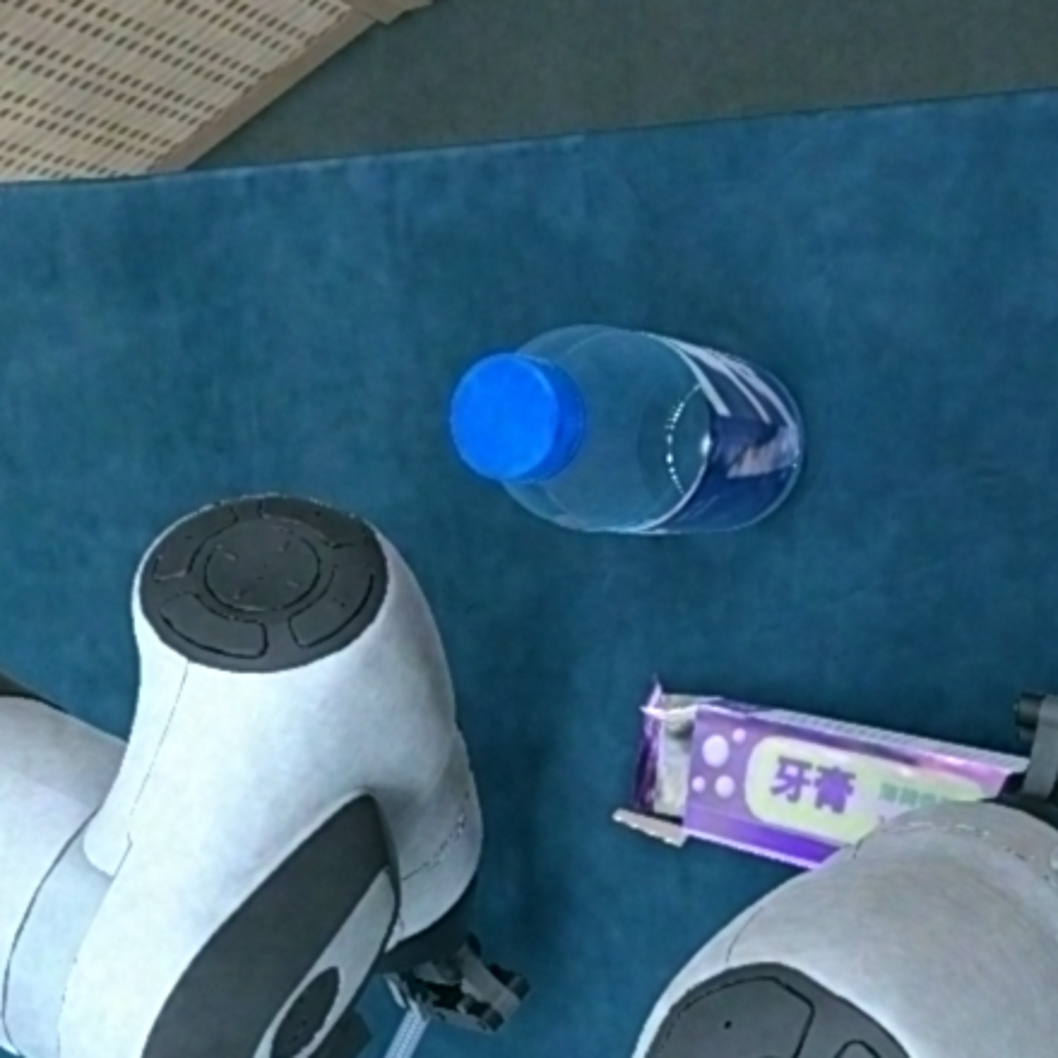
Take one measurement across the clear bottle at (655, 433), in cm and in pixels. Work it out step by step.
True span ≈ 6.7 cm
Endpoints: (643, 533), (668, 339)
Span in pixels = √((668 - 643)² + (533 - 339)²) = 196 px
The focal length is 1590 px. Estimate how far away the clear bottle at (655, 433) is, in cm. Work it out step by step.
Depth = focal length · true span / span in pixels = 1590 · 6.7 / 196 = 54.4 cm
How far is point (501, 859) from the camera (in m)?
0.740
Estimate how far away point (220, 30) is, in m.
1.424
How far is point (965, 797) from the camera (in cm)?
60.1
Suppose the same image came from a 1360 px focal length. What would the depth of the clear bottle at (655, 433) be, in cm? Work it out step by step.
Depth = focal length · true span / span in pixels = 1360 · 6.7 / 196 = 46.5 cm
